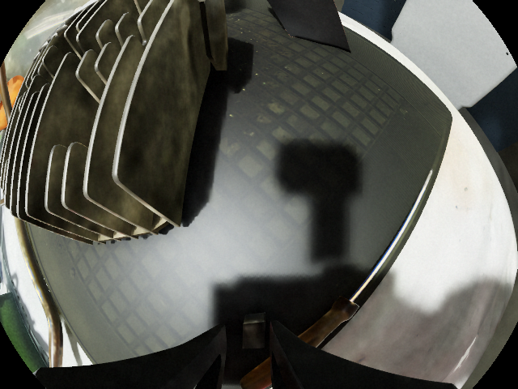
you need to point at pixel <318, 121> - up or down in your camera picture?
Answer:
up
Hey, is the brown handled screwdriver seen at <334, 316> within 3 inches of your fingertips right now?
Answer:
Yes.
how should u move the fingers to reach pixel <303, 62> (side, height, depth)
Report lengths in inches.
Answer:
1.7 to the right, 6.9 up and 2.4 forward
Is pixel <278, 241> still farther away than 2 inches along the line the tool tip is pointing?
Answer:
No.
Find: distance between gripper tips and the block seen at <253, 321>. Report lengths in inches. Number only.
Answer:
0.5
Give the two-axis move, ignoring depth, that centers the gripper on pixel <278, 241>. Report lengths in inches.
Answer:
0.6 to the right and 1.5 up
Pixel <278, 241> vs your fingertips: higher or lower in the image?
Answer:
Higher.
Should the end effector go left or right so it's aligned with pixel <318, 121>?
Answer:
right
